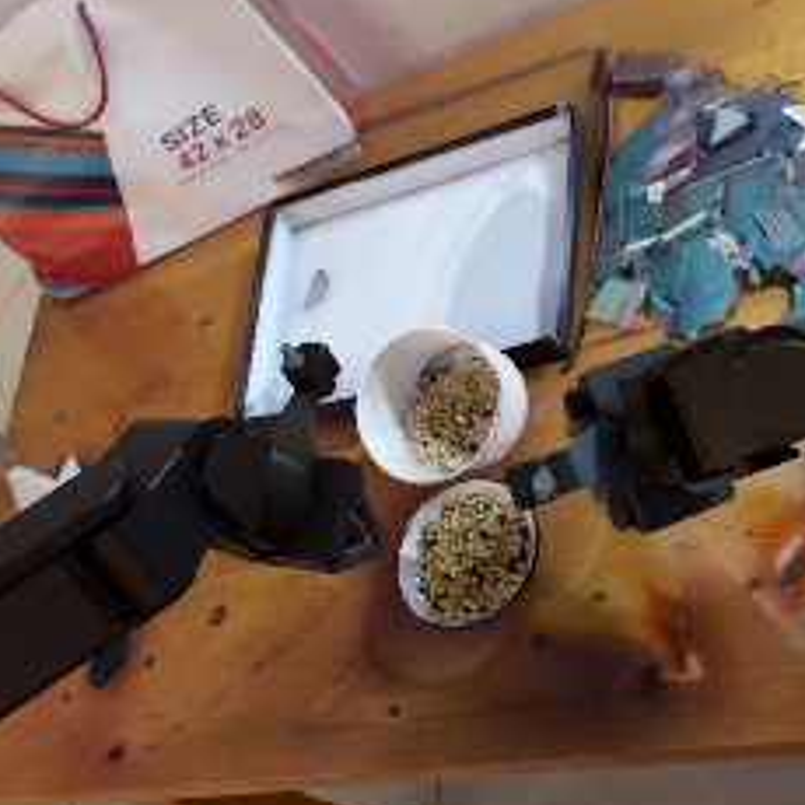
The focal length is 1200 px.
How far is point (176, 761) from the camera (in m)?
0.985
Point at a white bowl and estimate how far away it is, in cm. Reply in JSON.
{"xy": [411, 554], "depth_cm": 90.1}
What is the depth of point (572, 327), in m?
0.953
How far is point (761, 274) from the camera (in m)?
0.881
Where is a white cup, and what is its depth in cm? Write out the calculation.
Location: (379, 397)
Edge pixels: (357, 428), (519, 374)
Size in pixels = sqrt((519 - 357)^2 + (428 - 374)^2) = 171 px
Real size: about 13.0 cm
Distance from the camera = focal length * real size / size in pixels = 1200 * 13.0 / 171 = 91.2 cm
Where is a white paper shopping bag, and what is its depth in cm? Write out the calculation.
Location: (159, 124)
Edge pixels: (35, 0), (195, 240)
Size in pixels = sqrt((195 - 35)^2 + (240 - 0)^2) = 288 px
Real size: about 28.1 cm
Distance from the camera = focal length * real size / size in pixels = 1200 * 28.1 / 288 = 117.1 cm
